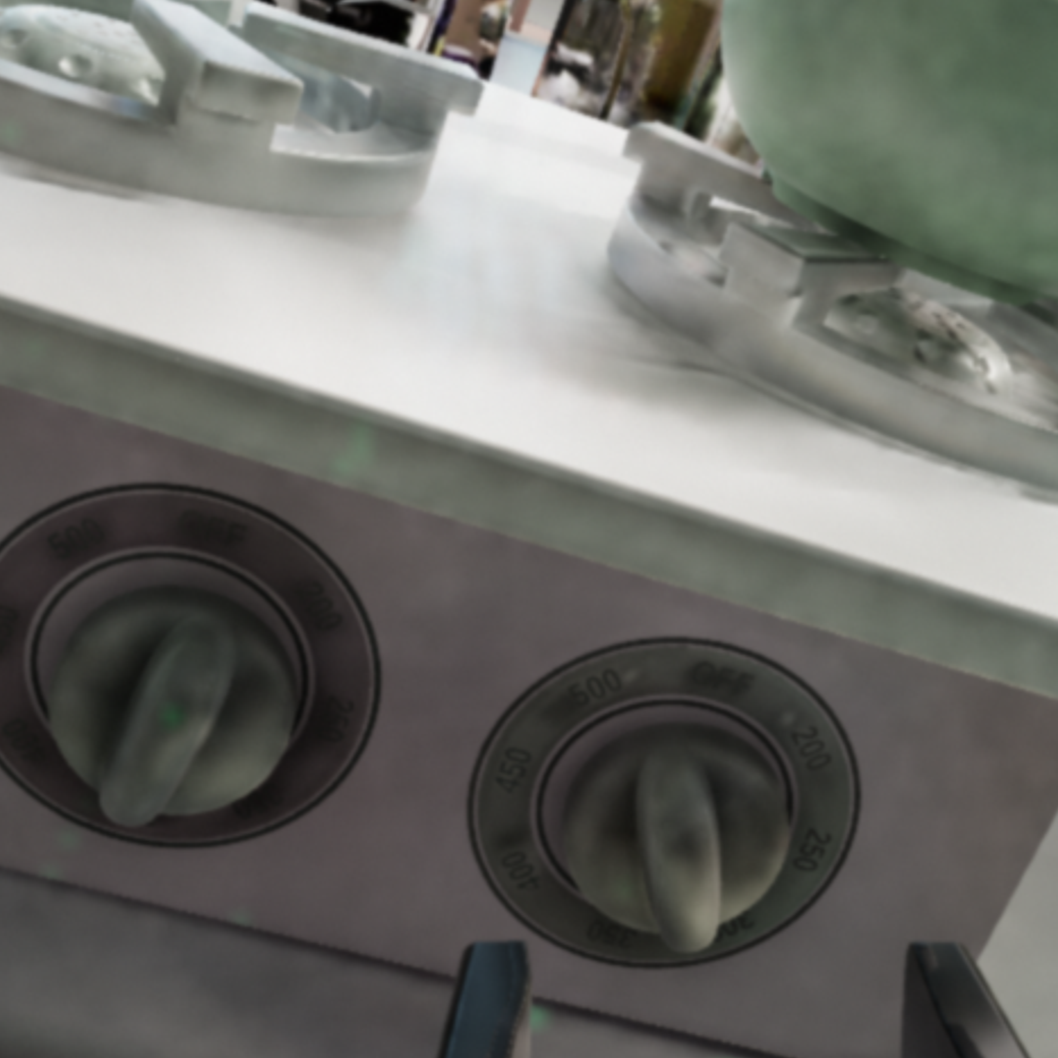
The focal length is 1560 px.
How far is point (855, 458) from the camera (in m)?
0.257
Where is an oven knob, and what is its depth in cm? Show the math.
Pixel: (723, 825)
Opposite edges: (595, 906), (754, 748)
Apparent size = √((754 − 595)² + (906 − 748)²) = 224 px
Physical size ≈ 3.4 cm
Depth = focal length × physical size / apparent size = 1560 × 3.4 / 224 = 23.7 cm
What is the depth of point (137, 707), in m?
0.204
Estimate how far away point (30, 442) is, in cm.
20.8
